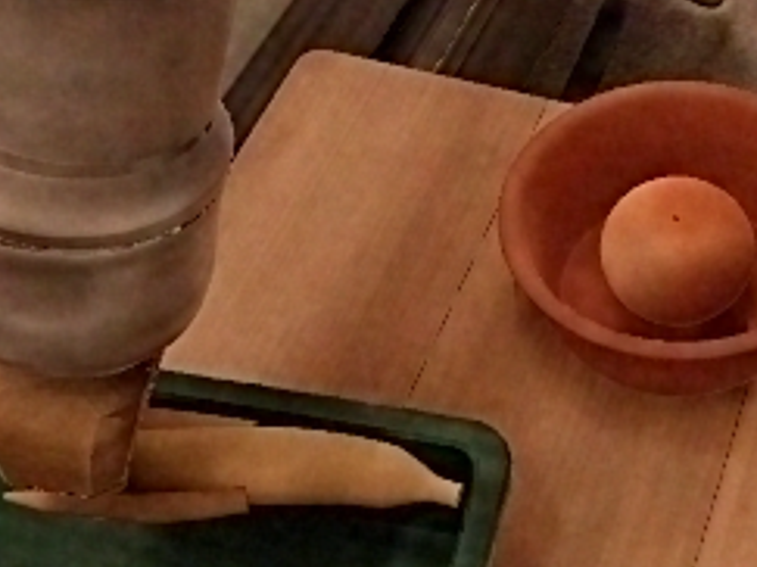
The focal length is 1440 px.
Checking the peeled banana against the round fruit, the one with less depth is the peeled banana.
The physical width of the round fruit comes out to 7 cm.
